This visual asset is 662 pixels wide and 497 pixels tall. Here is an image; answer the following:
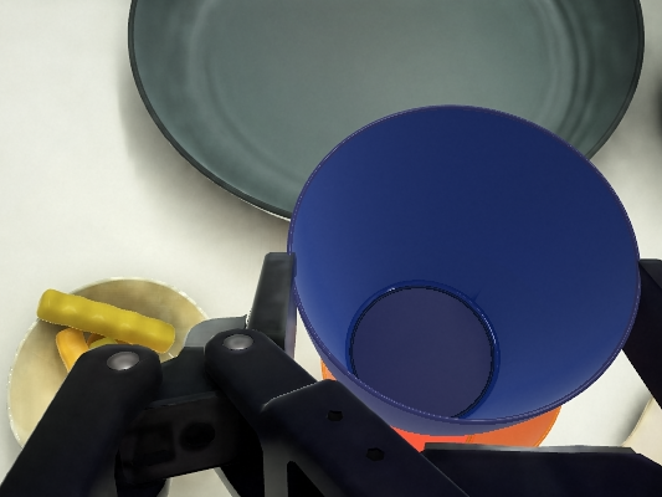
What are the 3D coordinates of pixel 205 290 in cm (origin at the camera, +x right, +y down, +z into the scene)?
(-5.8, 1.9, 32.8)

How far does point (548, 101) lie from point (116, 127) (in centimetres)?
22.1

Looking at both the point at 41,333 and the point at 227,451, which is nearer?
the point at 227,451

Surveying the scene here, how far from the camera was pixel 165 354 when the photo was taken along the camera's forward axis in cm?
30.8

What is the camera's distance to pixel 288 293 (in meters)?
0.143

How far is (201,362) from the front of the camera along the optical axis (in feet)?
0.410

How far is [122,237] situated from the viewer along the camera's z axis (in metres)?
0.340

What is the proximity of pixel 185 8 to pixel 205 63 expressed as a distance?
0.038m

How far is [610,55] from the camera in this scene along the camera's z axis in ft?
1.180

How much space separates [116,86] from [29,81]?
48 millimetres

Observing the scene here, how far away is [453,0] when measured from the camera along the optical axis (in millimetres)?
395

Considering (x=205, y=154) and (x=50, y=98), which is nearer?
(x=205, y=154)

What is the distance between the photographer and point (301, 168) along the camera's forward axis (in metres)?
0.348

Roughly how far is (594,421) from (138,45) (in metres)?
0.270

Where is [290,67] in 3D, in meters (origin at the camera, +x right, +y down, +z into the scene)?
(-0.022, -0.095, 0.376)

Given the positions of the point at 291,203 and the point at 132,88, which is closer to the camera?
the point at 291,203

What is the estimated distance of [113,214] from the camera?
1.134 feet
